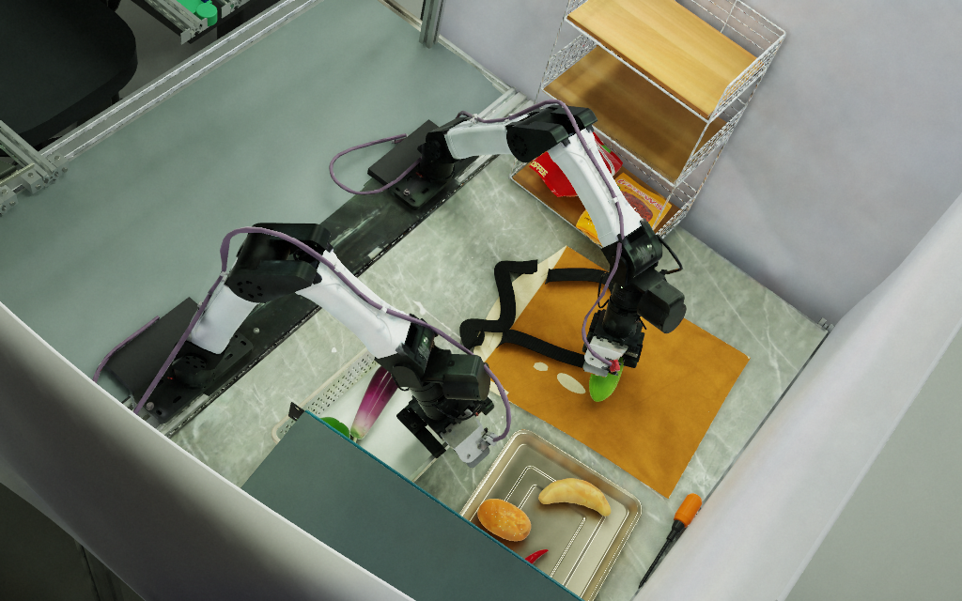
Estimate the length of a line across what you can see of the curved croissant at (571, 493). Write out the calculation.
True span: about 10.3 cm
Endpoints: (544, 488), (606, 500)
Span in pixels = sqrt((606 - 544)^2 + (500 - 488)^2) = 63 px
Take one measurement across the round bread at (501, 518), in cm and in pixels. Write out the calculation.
True span: about 8.8 cm
Endpoints: (479, 507), (529, 532)
Span in pixels = sqrt((529 - 479)^2 + (532 - 507)^2) = 56 px
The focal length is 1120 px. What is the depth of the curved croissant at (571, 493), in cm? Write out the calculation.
Depth = focal length * true span / span in pixels = 1120 * 10.3 / 63 = 183.1 cm
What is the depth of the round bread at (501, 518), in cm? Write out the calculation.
Depth = focal length * true span / span in pixels = 1120 * 8.8 / 56 = 176.0 cm
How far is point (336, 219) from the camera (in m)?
2.044
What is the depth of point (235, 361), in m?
1.828
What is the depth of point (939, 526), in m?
2.793
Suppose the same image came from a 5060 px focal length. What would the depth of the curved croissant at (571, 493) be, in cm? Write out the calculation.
Depth = focal length * true span / span in pixels = 5060 * 10.3 / 63 = 827.3 cm
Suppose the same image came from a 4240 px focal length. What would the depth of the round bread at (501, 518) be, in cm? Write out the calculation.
Depth = focal length * true span / span in pixels = 4240 * 8.8 / 56 = 666.3 cm
